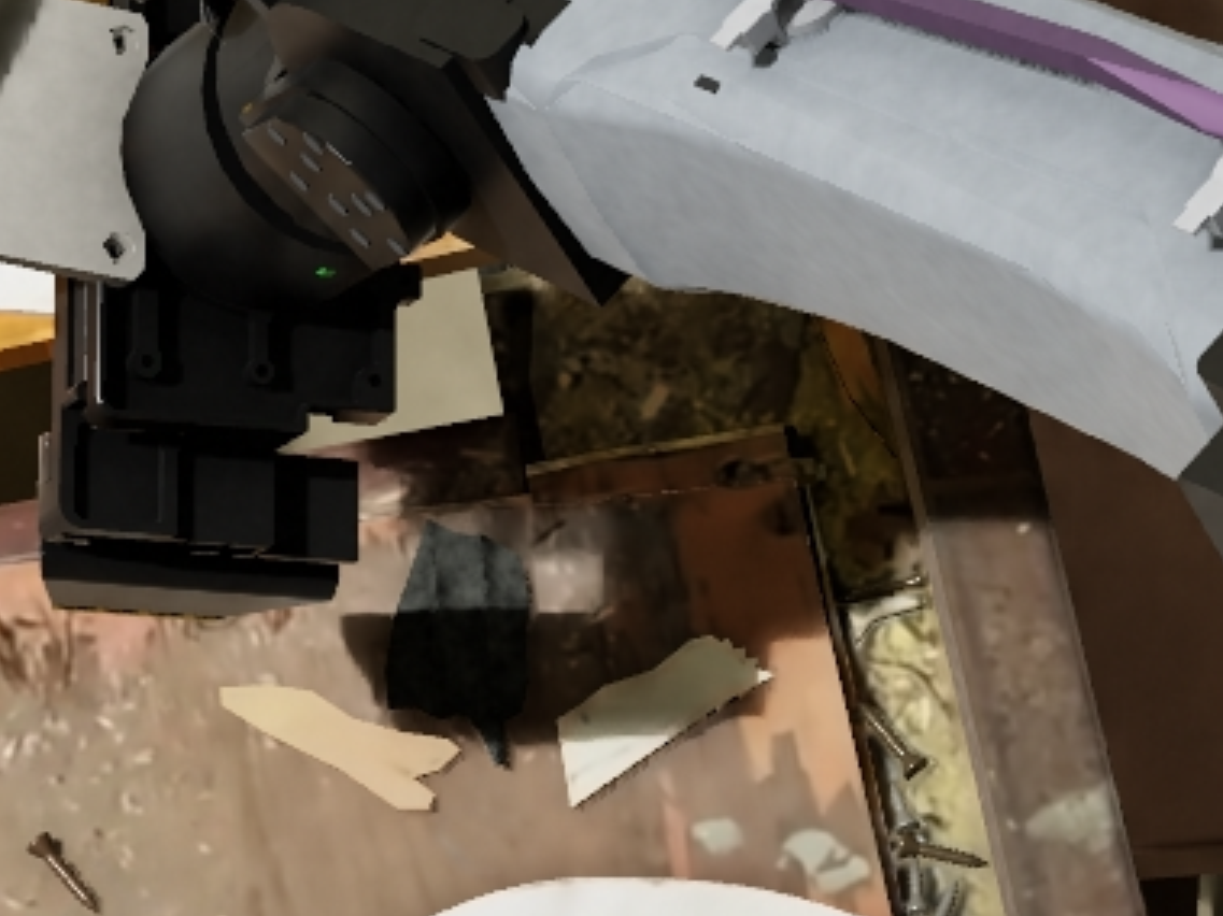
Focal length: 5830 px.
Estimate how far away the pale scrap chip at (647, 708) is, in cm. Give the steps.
Physical span ≈ 4.5 cm
Endpoints: (565, 763), (741, 648)
Span in the image = √((741 - 565)² + (763 - 648)²) = 210 px
Distance = focal length · physical span / span in the image = 5830 · 4.5 / 210 = 124.9 cm
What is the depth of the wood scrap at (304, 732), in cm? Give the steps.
Physical span ≈ 4.7 cm
Endpoints: (222, 703), (425, 775)
Span in the image = √((425 - 222)² + (775 - 703)²) = 215 px
Distance = focal length · physical span / span in the image = 5830 · 4.7 / 215 = 127.4 cm
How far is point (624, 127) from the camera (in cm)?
88.9
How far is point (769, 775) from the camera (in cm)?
122.1
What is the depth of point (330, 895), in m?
1.22
